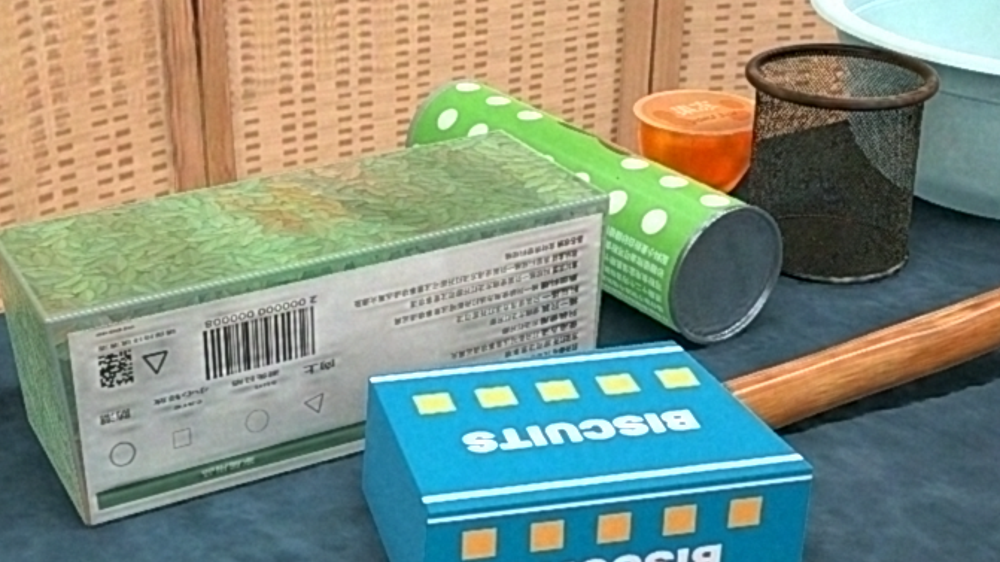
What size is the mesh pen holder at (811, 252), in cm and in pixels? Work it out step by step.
Actual size ≈ 13.3 cm
Opposite edges: (842, 43), (842, 284)
Size in the image = 284 - 43 = 241 px
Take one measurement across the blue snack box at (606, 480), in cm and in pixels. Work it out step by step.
Actual size ≈ 16.4 cm
Opposite edges: (369, 508), (801, 457)
Size in the image = sqrt((801 - 369)^2 + (508 - 457)^2) = 435 px
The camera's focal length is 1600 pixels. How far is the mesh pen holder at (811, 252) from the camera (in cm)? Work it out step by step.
Distance = focal length * actual size / size in the image = 1600 * 13.3 / 241 = 88.3 cm
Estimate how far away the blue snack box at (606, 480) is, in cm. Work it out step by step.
Distance = focal length * actual size / size in the image = 1600 * 16.4 / 435 = 60.3 cm
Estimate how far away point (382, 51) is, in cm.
140.6
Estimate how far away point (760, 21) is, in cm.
155.3
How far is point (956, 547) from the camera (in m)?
0.616
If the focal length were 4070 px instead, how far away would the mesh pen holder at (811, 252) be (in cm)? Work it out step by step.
Distance = focal length * actual size / size in the image = 4070 * 13.3 / 241 = 224.6 cm
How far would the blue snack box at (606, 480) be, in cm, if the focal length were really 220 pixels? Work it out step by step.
Distance = focal length * actual size / size in the image = 220 * 16.4 / 435 = 8.3 cm
